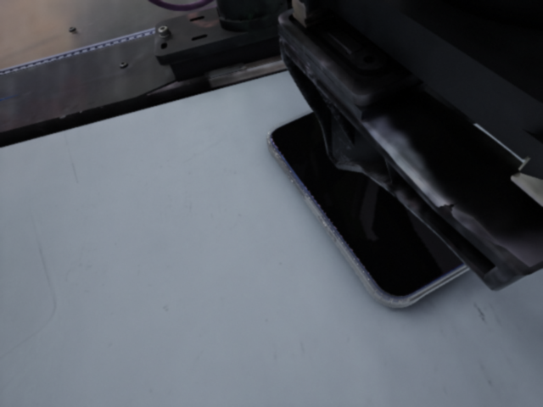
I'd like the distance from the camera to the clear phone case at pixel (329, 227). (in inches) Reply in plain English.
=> The depth is 7.1 inches.
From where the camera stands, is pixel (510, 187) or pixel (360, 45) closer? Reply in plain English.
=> Pixel (510, 187) is nearer.
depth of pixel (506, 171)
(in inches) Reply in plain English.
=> Pixel (506, 171) sits about 2.6 inches away.
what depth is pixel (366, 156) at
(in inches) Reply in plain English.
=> 5.2 inches, roughly.
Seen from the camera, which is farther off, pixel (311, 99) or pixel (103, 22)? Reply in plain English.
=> Farther: pixel (103, 22)
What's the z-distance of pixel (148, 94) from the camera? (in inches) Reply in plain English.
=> Approximately 12.1 inches.
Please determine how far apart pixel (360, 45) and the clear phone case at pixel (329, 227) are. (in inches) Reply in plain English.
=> 4.3 inches or so.
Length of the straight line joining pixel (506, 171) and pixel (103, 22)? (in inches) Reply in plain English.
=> Estimated: 20.0 inches.
